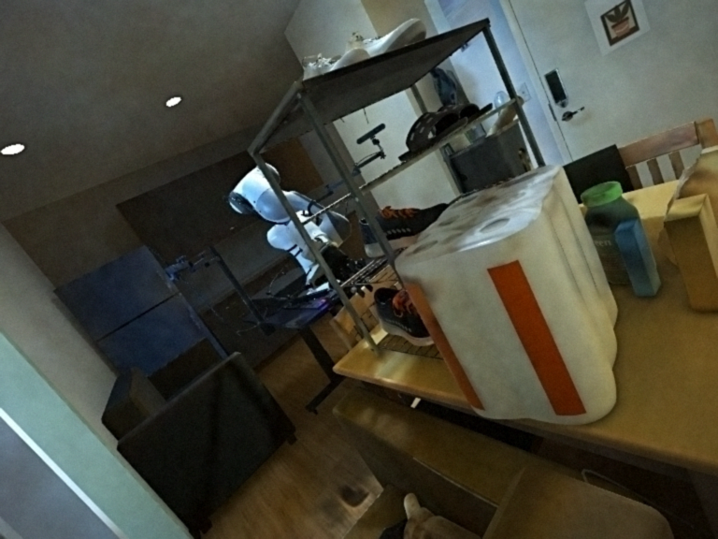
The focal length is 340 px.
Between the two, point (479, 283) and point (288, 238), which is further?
point (288, 238)

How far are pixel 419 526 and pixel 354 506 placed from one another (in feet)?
3.314

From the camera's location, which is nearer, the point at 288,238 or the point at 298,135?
the point at 298,135

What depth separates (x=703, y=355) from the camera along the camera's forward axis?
0.464 meters

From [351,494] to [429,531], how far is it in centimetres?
108.6

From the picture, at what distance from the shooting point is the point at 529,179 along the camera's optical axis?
57.2 cm

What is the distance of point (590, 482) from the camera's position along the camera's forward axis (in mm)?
478

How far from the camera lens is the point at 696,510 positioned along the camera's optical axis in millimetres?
903

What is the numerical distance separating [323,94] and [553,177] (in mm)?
433

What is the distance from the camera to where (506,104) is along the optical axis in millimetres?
880

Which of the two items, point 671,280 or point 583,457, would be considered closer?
point 671,280

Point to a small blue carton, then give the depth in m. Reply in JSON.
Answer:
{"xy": [643, 285], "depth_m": 0.608}

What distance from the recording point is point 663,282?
2.043 feet

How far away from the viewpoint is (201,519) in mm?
1786

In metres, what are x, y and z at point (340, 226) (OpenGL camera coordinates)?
(-0.059, 0.138, -1.093)

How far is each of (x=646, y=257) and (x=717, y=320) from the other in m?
0.139

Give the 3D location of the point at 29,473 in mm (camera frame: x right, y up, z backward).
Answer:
(-1290, -800, -1320)

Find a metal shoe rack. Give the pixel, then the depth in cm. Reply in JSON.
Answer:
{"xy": [354, 89], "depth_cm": 73.9}

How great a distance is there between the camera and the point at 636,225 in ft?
1.919
